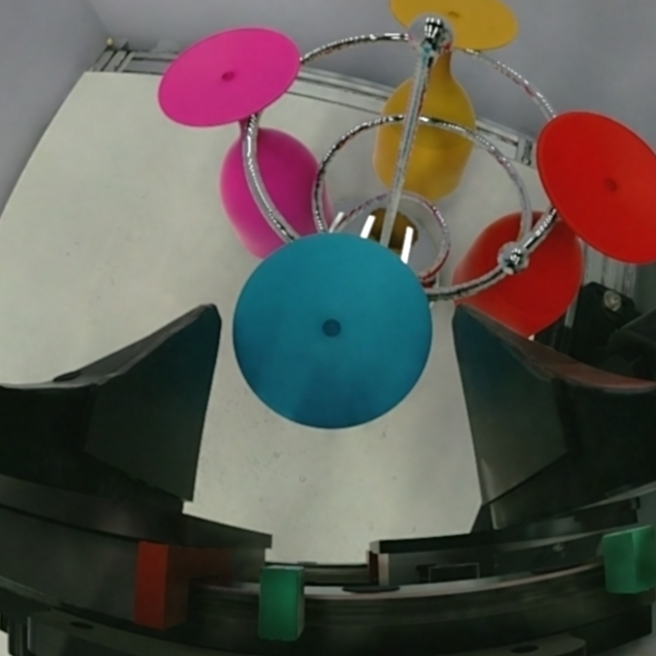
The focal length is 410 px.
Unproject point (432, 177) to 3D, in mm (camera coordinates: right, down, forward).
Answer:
(80, -117, 298)

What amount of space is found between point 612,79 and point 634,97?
0.038m

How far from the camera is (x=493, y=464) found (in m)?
0.110

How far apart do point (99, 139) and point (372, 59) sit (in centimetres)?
37.4

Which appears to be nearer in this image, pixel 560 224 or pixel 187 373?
pixel 187 373

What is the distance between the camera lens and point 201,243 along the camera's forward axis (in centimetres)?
42.0

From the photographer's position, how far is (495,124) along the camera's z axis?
18.81 inches

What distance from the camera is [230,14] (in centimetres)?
42.8

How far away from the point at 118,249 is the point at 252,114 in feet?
1.082

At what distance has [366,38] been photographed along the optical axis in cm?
18.3

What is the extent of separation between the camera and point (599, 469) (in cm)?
6.1

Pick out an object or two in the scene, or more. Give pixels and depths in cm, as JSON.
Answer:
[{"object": "blue wine glass", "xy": [295, 335], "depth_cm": 15.5}, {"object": "silver round-based rack", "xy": [428, 29], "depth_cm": 9.5}]

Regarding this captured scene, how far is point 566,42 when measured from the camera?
1.016 feet

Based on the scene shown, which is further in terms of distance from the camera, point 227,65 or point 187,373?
point 227,65

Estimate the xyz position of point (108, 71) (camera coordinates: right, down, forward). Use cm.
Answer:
(-34.3, -39.7, 49.4)

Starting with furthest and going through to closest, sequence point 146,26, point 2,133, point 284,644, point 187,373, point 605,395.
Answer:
point 146,26 > point 2,133 > point 187,373 > point 605,395 > point 284,644

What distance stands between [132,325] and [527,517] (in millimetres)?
416

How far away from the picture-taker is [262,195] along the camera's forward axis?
164mm
